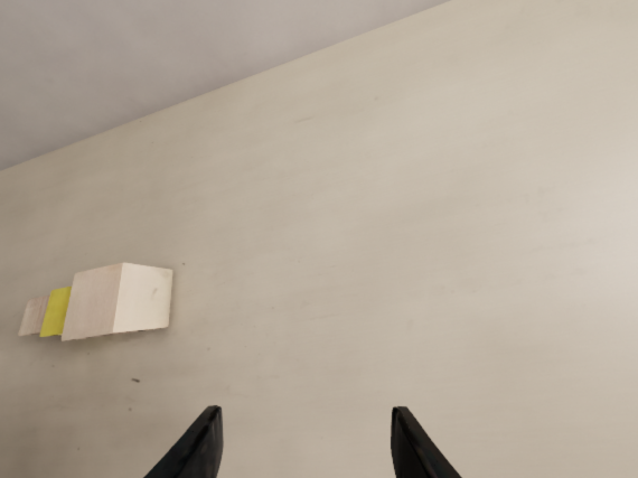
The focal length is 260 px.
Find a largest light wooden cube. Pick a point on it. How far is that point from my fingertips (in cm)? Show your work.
Where the fingertips would meet: pixel (306, 422), depth ~ 10.6 cm
Largest light wooden cube: pixel (127, 284), depth ~ 31.5 cm
Forward = object depth - fingertip depth = 31.5 - 10.6 = 20.9 cm
Right of the fingertips ~ -22.8 cm
Down from the fingertips ~ 0.3 cm
Straight-line distance = sqrt(forward**2 + right**2 + down**2) = sqrt(20.9**2 + (-22.8)**2 + 0.3**2) = 30.9 cm
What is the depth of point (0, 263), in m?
0.509
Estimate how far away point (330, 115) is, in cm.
40.5
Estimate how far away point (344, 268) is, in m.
0.320
